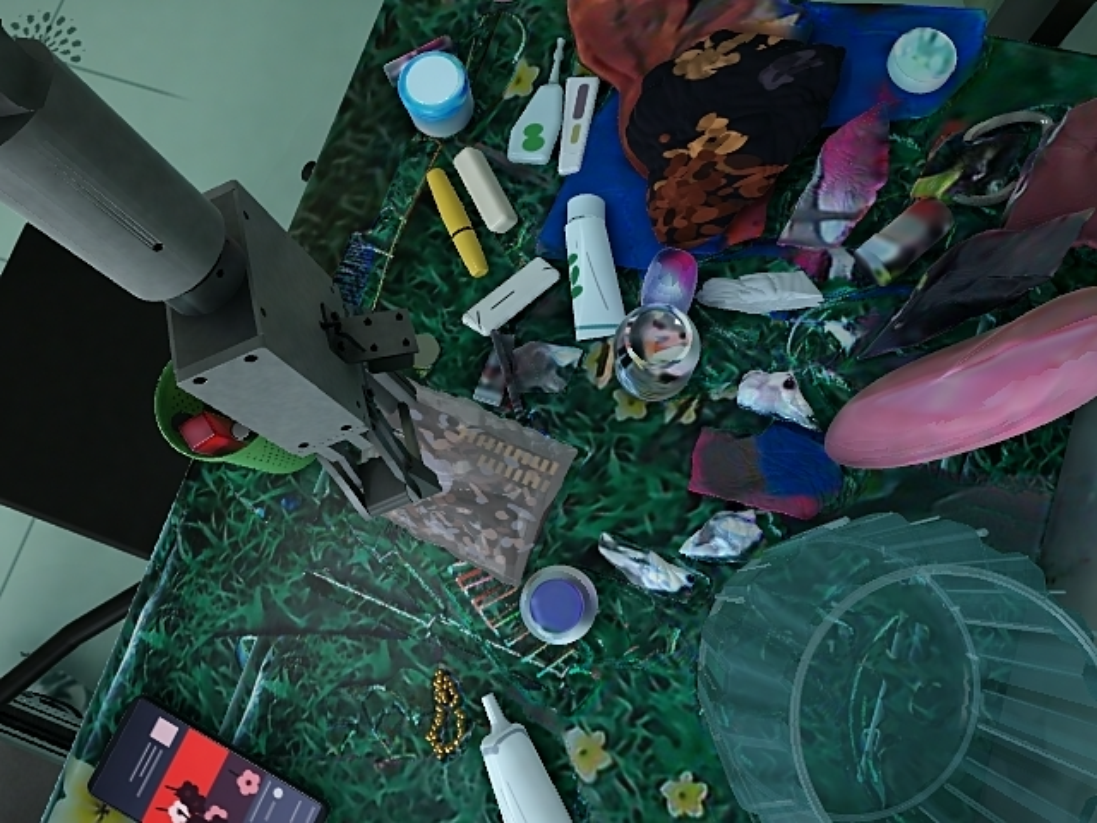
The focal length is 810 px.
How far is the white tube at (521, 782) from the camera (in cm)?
52.6
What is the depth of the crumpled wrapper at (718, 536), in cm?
57.2
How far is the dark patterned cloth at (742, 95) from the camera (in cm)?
61.4
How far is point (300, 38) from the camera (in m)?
1.54
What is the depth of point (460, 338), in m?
0.62
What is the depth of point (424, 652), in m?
0.58
